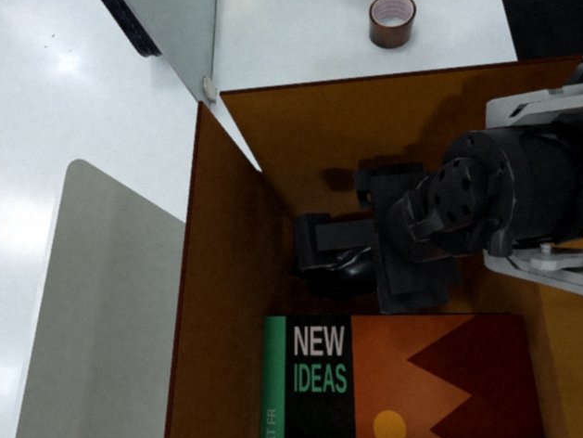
Estimate the distance from the camera to the brown tape roll near (395,6). Answer: 68.7 centimetres
Tell me how far into the scene the spot at (321,246) sits, measured from the camera. Answer: 27.6 centimetres
From this vantage point, how far off is the spot at (97,401)? Answer: 36.1 centimetres
How far away does the spot at (392,89) sit from the point where this was shot? Answer: 27.6 centimetres
Which one's further back, the spot at (451,409) or the spot at (115,240)? Answer: the spot at (115,240)
Along the viewing direction, how far away is the spot at (197,263)? Answer: 26.1 centimetres
Find the distance between the spot at (577,117) and the camera. Answer: 79.9 centimetres
The spot at (392,89) to the spot at (451,409), how far? Answer: 30.4 centimetres
